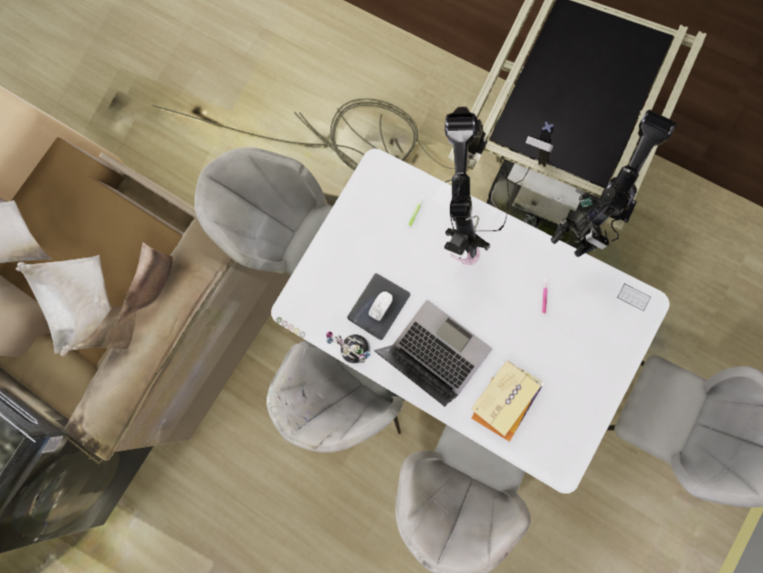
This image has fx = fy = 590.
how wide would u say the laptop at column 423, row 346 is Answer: The laptop at column 423, row 346 is roughly 1.0 feet across.
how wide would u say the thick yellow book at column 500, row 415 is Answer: The thick yellow book at column 500, row 415 is roughly 0.5 feet across.
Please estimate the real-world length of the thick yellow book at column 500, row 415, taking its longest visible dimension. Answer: A ruler laid along the thick yellow book at column 500, row 415 would read about 0.7 feet.
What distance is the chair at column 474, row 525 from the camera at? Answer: The chair at column 474, row 525 sits 6.6 feet from the camera.
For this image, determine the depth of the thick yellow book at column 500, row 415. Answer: The thick yellow book at column 500, row 415 lies at roughly 6.4 feet from the camera.
